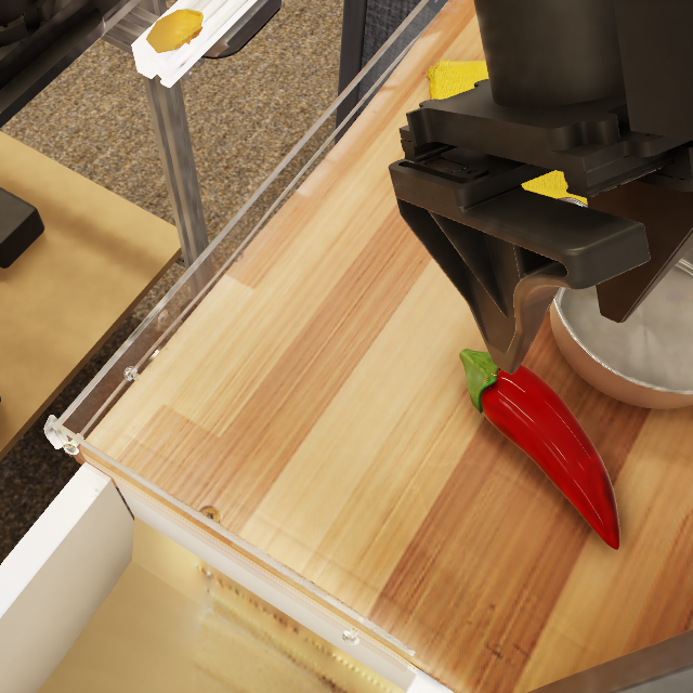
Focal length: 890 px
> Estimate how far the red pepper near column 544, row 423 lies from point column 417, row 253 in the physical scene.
111 millimetres
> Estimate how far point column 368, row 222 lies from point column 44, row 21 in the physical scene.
197 millimetres
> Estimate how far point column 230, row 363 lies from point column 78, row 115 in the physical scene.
881 millimetres
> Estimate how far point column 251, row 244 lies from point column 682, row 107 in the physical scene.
287 millimetres
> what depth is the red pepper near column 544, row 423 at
352 millimetres
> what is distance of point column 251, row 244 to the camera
421 millimetres
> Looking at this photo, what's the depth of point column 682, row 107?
154 millimetres
